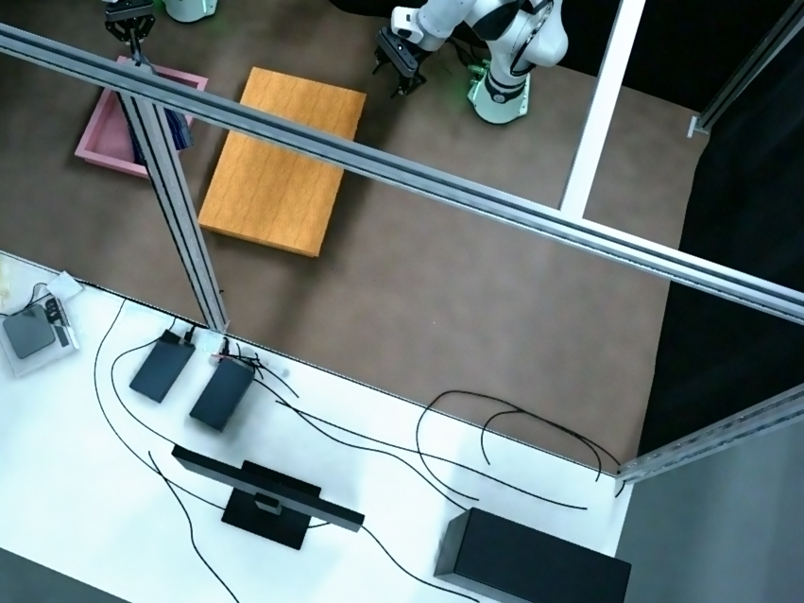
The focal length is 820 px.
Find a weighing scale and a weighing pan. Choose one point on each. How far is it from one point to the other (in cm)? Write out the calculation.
Weighing scale: pixel (54, 352), depth ~ 227.3 cm
Weighing pan: pixel (39, 334), depth ~ 227.7 cm
Gap in the image plane ~ 6.6 cm
Depth gap = 227.7 - 227.3 = 0.4 cm
Straight-line distance = sqrt(gap in the image plane**2 + depth gap**2) = sqrt(6.6**2 + 0.4**2) = 6.6 cm
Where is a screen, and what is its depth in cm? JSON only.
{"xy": [282, 497], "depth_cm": 190.0}
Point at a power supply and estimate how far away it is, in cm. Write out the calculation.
Pixel: (150, 378)
Edge pixels: (143, 395), (181, 337)
Size in the image = sqrt((181 - 143)**2 + (395 - 337)**2) = 69 px
Real size ~ 18.9 cm
Distance = focal length * real size / size in the image = 820 * 18.9 / 69 = 224.6 cm
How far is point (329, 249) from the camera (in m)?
2.42
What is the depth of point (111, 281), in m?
2.38
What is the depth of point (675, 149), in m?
2.54
